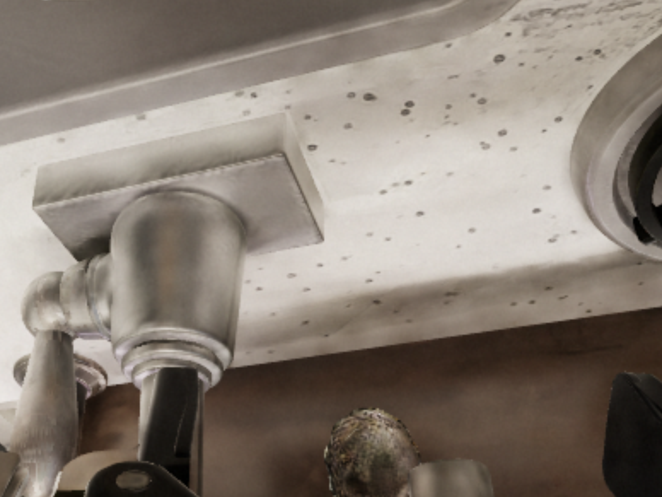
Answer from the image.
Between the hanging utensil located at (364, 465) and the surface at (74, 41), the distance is 7.2 in.
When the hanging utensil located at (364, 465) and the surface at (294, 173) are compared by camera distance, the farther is the hanging utensil located at (364, 465).
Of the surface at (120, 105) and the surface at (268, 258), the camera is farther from the surface at (268, 258).
